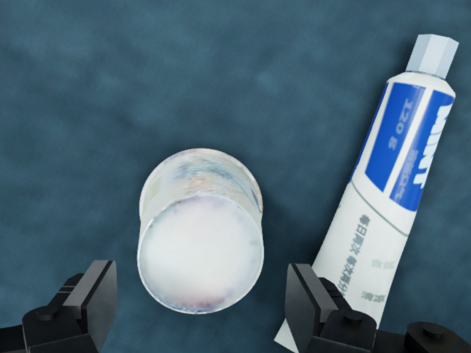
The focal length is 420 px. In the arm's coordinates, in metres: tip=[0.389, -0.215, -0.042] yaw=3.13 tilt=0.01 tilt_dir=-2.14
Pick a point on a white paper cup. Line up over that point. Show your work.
White paper cup: at (221, 261)
Spot straight below the gripper: (202, 260)
Offset right in the image: about 0.008 m
Offset up in the image: about -0.001 m
Image right, in the arm's axes = (cos(yaw), sin(yaw)) = (cos(3.13), sin(3.13)) = (-1.000, 0.012)
Image up, in the arm's axes = (-sin(yaw), cos(yaw)) = (-0.012, -1.000)
Move = offset right * image right + offset up * image up = 0.008 * (-1.000, 0.012) + (-0.001) * (-0.012, -1.000) = (-0.008, 0.001) m
Goal = tip + move = (0.389, -0.215) + (-0.008, 0.001) = (0.381, -0.214) m
Length of the move = sqrt((-0.008)^2 + 0.001^2) = 0.008 m
Lined up before the move (within 0.02 m)? 0.008 < 0.02, so yes
